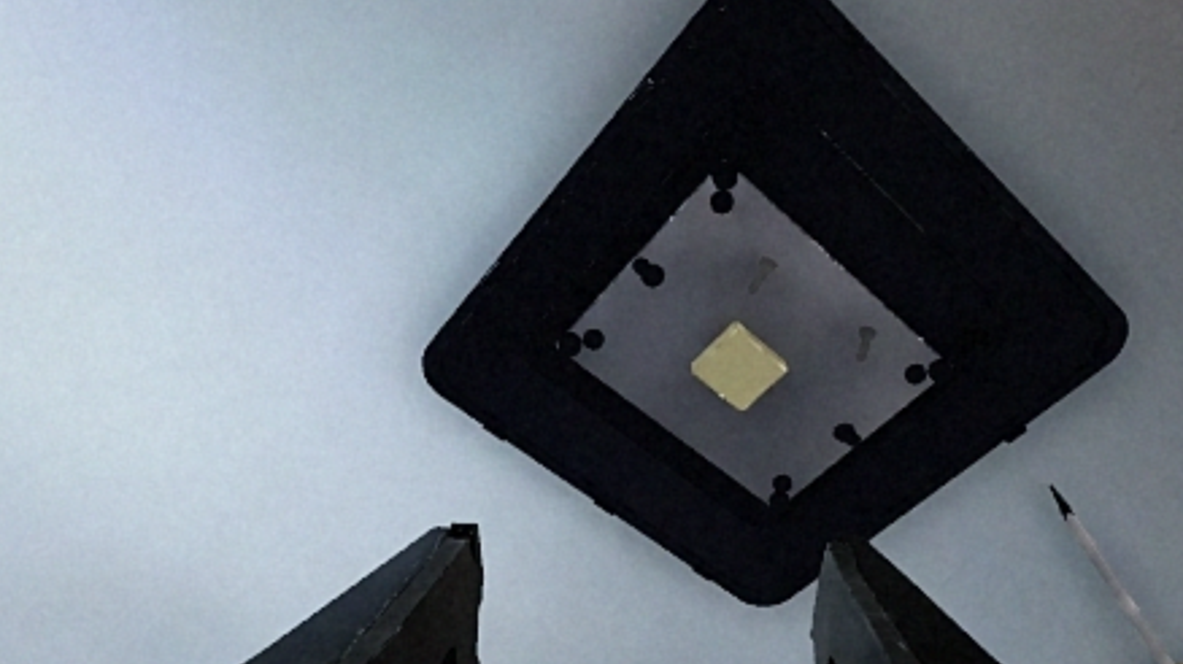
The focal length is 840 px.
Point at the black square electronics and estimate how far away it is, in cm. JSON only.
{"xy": [808, 114], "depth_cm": 15.2}
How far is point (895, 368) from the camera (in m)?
0.176
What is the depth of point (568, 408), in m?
0.187
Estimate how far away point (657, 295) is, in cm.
16.9
